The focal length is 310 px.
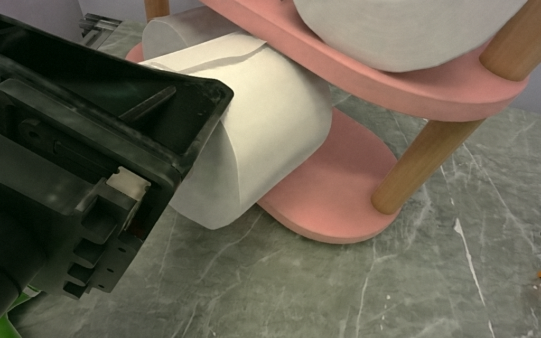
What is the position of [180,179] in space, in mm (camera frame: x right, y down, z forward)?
(-26, 3, 88)

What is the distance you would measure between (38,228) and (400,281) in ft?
1.009

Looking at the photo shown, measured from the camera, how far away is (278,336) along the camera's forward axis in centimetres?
25.5

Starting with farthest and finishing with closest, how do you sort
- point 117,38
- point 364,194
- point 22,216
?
point 117,38 → point 364,194 → point 22,216

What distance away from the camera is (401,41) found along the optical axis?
150mm

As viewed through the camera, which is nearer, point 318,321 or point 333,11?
point 333,11

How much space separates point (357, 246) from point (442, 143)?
137 mm

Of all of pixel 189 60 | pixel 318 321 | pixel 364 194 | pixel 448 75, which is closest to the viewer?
pixel 189 60

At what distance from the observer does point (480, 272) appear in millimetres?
327

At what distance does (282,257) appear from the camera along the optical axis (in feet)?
0.975

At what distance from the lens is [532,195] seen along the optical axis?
0.417 m

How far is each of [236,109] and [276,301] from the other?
189 mm

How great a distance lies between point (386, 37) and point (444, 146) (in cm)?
12.0

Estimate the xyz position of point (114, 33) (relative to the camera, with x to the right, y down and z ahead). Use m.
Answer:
(-0.238, -0.208, 0.472)

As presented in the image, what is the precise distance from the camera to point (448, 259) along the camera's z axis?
1.085 ft

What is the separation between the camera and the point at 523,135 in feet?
1.644

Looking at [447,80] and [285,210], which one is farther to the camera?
[285,210]

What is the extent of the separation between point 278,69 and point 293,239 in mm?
184

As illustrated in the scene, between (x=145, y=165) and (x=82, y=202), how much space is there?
0.057ft

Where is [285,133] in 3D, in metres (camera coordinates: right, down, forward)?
(0.009, -0.021, 0.182)

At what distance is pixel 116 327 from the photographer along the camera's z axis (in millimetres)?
238

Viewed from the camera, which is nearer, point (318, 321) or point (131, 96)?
point (131, 96)

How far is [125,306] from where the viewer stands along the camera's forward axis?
9.75 inches
